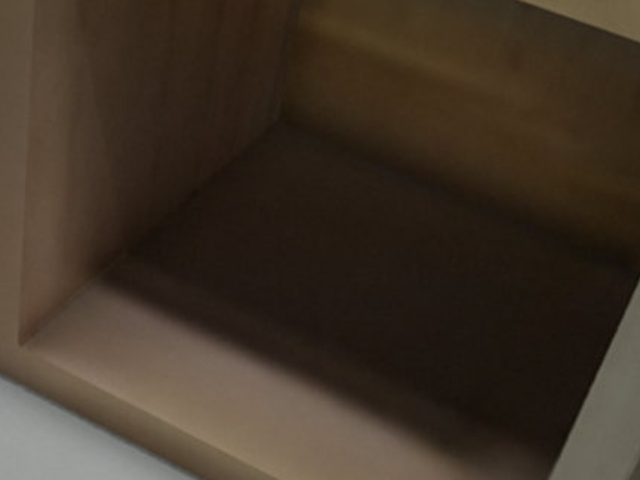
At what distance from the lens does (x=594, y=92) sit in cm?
20.2

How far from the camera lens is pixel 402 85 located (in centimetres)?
21.6

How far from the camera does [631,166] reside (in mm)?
205

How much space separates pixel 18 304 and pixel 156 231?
0.120 feet

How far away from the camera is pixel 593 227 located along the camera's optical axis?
0.213 m

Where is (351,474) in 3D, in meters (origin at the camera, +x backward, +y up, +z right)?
(-0.161, -0.031, 0.004)

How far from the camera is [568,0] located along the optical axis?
11.2 cm

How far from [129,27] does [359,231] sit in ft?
0.202

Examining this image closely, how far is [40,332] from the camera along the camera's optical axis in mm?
171

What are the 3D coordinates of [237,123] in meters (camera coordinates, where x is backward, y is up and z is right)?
(-0.212, 0.020, -0.014)

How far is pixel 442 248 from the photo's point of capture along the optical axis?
0.208 m

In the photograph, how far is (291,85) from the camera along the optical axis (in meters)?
0.226

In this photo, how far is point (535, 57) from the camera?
0.667ft

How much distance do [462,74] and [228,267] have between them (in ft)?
0.175

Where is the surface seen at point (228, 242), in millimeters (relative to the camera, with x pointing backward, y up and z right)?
(-197, 0, -15)
